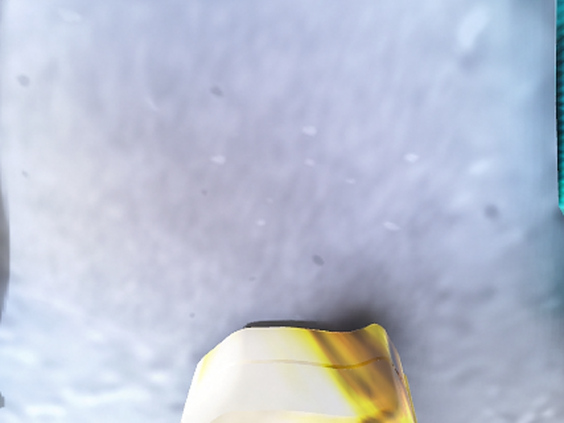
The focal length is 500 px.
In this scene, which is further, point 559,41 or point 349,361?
point 349,361

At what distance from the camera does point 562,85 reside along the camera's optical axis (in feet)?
0.239

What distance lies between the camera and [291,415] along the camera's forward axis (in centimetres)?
8.9

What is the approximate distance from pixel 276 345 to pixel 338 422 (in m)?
0.020

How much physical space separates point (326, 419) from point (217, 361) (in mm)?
27

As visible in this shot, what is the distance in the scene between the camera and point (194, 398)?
0.102 m

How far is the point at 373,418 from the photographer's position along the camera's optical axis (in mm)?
89

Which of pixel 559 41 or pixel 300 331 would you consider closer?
pixel 559 41

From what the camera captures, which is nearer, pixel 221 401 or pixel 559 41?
pixel 559 41

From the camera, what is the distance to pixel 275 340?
104 millimetres

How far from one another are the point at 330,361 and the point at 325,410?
0.012m

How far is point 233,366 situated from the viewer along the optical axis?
0.099 m

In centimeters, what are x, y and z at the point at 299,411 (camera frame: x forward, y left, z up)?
(8.9, -0.3, -3.6)

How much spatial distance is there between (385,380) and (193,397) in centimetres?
3.9

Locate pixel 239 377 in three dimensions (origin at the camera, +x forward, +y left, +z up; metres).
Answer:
(0.096, 0.008, -0.032)

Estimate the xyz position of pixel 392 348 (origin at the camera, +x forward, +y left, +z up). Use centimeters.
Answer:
(10.7, -2.4, -2.9)

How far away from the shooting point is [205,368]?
0.107 metres

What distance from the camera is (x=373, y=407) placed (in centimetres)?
9.0

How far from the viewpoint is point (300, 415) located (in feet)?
0.293

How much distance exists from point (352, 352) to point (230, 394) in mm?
27
